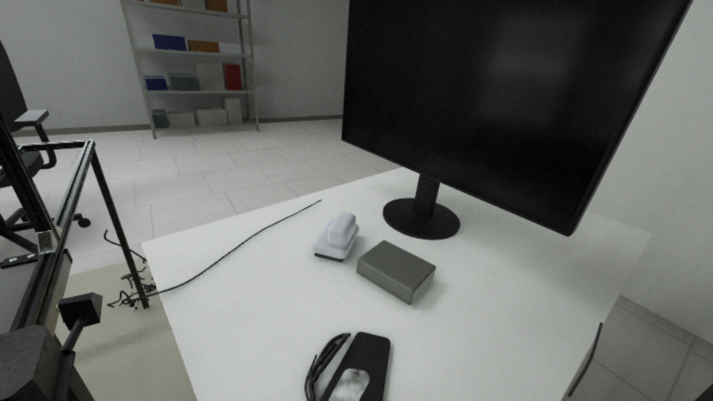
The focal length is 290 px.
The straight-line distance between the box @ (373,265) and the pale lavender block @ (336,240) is 87 millimeters.
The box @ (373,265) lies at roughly 517 millimeters from the camera.
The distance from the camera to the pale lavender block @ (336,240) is 552 millimeters.
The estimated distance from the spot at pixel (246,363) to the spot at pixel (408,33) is 661 millimeters.
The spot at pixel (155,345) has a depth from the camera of 1135 millimeters.
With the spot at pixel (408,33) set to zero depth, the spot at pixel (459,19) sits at -86 millimeters.
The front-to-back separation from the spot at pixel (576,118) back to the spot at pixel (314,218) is 286 millimeters.
